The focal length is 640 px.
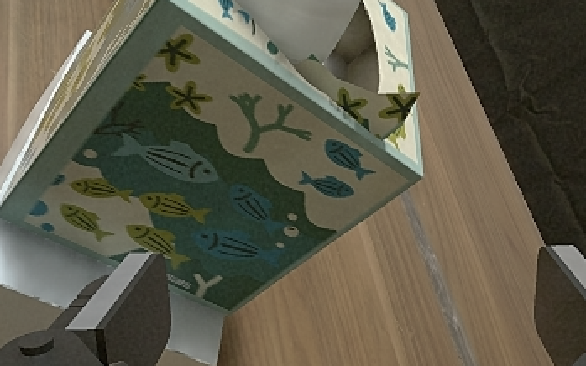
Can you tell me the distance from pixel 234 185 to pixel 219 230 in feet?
0.09

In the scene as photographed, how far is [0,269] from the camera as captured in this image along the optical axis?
255 millimetres

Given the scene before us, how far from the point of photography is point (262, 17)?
20.4 centimetres

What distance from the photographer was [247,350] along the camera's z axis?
408 mm

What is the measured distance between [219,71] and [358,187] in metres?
0.07

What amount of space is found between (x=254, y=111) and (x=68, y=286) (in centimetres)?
11.3

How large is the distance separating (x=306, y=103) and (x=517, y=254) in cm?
57.3

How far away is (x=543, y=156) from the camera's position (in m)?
0.81

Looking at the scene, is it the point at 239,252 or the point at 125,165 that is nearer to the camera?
the point at 125,165

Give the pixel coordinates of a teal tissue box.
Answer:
(230,146)

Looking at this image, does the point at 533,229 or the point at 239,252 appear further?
the point at 533,229

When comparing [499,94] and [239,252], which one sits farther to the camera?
[499,94]

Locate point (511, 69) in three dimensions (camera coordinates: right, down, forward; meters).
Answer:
(0.304, -0.158, 0.863)

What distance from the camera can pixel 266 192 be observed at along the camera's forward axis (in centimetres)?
24.9

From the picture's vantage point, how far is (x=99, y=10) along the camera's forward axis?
0.49m

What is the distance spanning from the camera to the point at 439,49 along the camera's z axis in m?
0.89

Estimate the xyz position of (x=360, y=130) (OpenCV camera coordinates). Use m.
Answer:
(0.024, -0.018, 0.220)

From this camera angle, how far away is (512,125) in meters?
0.85
